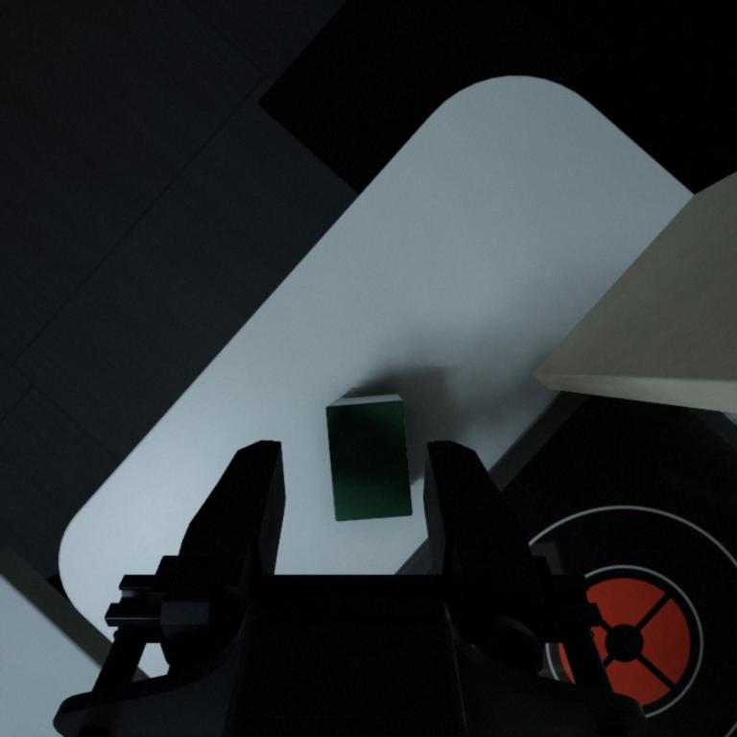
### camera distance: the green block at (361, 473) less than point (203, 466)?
Yes.

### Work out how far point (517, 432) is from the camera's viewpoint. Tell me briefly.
Seen from the camera, point (517, 432) lies at a depth of 196 mm.

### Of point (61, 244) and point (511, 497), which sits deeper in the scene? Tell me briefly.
Of point (61, 244) and point (511, 497), the one with the larger depth is point (61, 244).

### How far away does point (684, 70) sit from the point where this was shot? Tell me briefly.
The range from the camera to point (684, 70) is 732 mm.

